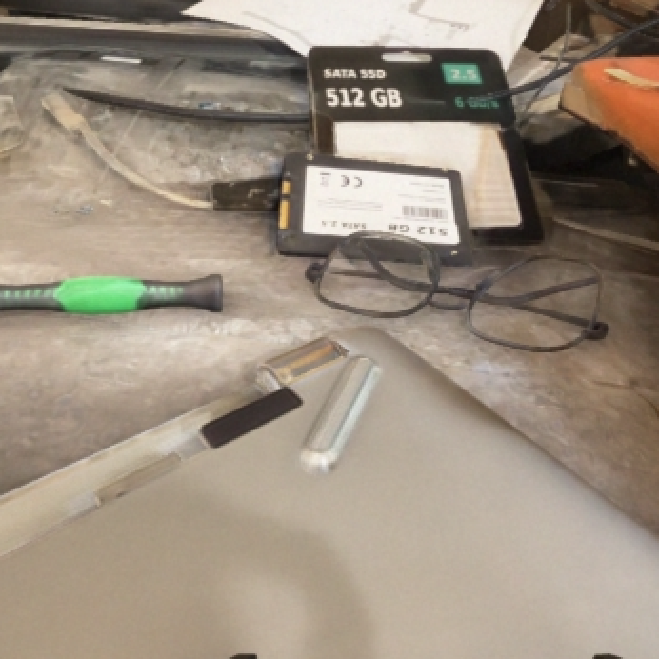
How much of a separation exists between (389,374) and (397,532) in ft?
0.196

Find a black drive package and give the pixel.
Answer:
(412, 122)

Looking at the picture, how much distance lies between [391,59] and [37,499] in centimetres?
31.4

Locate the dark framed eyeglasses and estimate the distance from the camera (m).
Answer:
[402, 284], 0.250 m

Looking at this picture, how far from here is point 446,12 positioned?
419 millimetres

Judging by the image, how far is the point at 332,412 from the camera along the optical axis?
169mm

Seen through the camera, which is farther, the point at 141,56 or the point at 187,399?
the point at 141,56

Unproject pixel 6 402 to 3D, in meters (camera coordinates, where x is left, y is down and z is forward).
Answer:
(0.102, 0.023, 0.195)

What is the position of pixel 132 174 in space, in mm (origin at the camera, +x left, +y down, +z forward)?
(102, -81, 312)

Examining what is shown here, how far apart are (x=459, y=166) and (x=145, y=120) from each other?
0.179 m

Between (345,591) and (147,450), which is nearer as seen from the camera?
(345,591)

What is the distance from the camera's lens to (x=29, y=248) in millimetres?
256

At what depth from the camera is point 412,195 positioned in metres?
0.307

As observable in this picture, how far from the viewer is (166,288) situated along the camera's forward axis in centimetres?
23.1

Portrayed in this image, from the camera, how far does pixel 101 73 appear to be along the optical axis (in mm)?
345

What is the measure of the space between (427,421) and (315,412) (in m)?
0.034

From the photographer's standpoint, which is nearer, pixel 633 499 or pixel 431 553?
pixel 431 553

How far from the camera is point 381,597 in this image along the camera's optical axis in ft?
0.421

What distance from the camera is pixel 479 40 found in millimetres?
395
